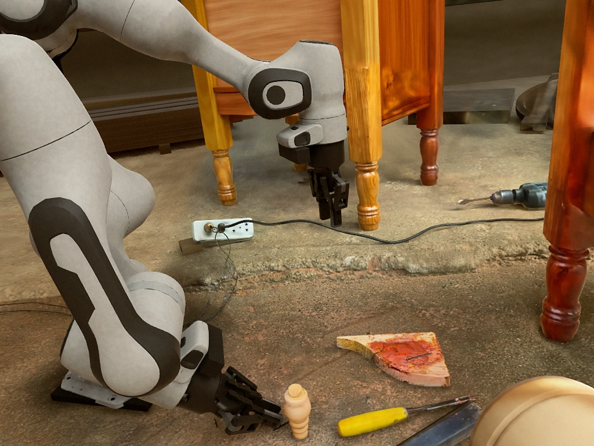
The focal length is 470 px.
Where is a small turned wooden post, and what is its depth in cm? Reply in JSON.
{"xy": [300, 408], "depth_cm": 71.4}
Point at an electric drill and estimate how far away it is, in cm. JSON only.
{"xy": [529, 191], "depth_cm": 133.9}
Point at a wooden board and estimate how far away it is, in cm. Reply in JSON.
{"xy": [420, 369], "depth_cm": 83.5}
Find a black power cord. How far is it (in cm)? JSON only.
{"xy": [517, 220], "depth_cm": 127.8}
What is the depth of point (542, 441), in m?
0.202
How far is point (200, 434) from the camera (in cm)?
78.0
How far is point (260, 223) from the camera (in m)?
1.247
